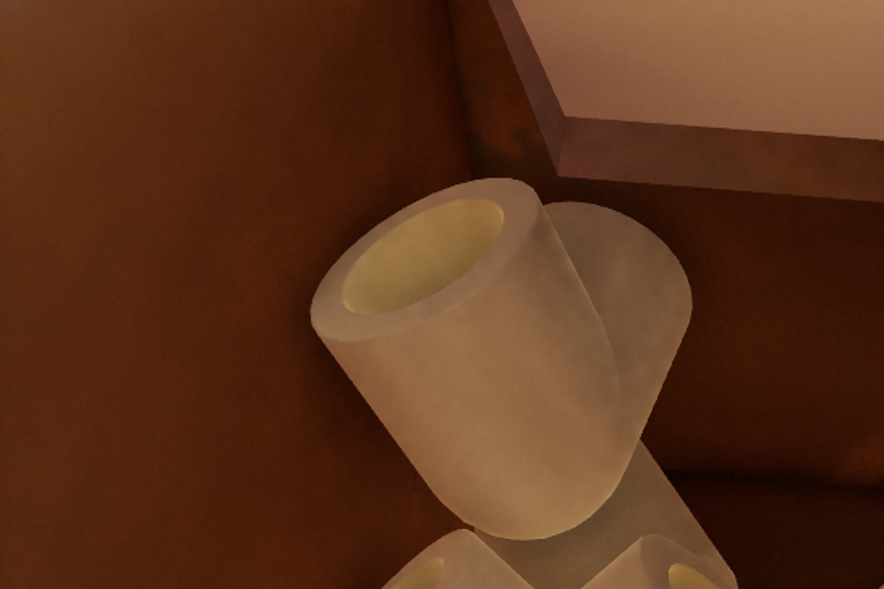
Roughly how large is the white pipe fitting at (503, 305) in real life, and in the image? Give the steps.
Actual span: about 4.6 cm
Opposite edges: (424, 197), (624, 471)
Span in pixels = sqrt((624 - 424)^2 + (471 - 197)^2) = 339 px
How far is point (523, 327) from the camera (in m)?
0.12
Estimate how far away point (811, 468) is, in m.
0.21
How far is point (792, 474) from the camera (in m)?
0.21
